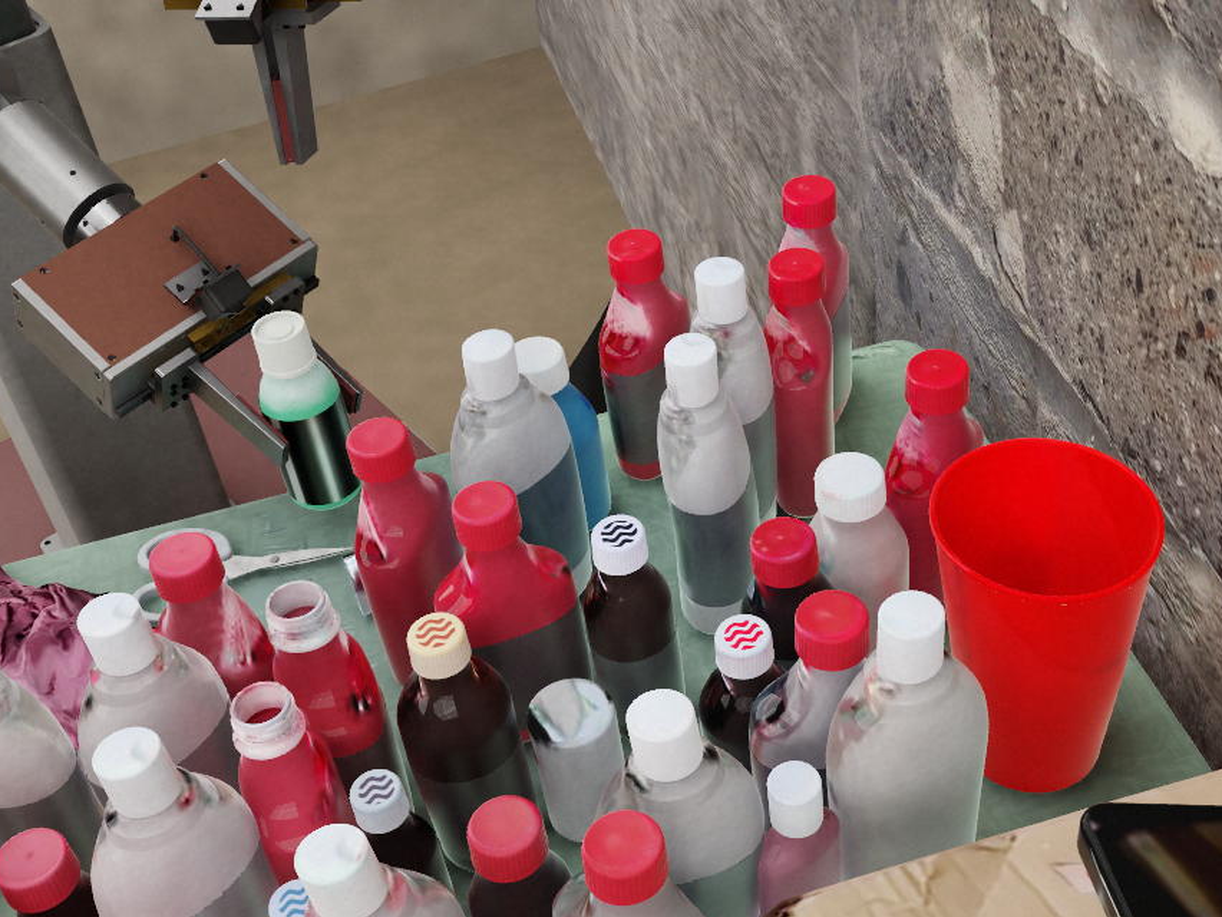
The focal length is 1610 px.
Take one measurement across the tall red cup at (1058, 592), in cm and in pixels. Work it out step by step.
Physical size ≈ 17.0 cm
Edges: (1033, 437), (1088, 773)
Apparent size = √((1088 − 1033)² + (773 − 437)²) = 340 px
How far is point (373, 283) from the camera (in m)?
2.47
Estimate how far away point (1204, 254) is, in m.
0.73
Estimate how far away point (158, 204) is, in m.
0.94
